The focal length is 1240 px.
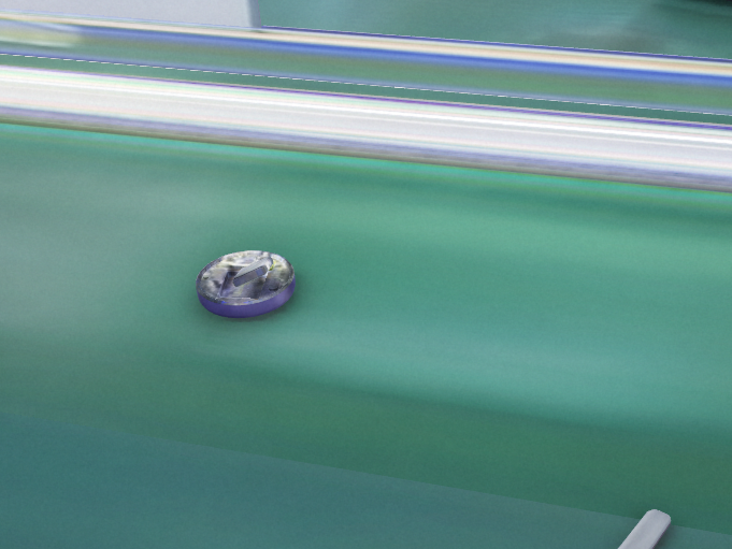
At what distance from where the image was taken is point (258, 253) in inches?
21.86

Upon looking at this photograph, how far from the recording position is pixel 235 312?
1.719ft

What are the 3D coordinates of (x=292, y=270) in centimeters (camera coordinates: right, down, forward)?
(-3.2, -0.2, 54.1)

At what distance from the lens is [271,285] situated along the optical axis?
532 millimetres

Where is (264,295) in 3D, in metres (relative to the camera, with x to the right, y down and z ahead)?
(-0.043, 0.009, 0.527)

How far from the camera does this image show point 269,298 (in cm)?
52.4

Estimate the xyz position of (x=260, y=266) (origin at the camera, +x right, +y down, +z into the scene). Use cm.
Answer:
(-4.3, -0.3, 51.4)

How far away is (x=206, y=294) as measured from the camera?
530mm

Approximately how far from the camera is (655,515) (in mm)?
405

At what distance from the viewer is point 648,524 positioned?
1.318ft

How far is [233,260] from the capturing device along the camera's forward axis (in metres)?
0.551

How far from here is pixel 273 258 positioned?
552mm
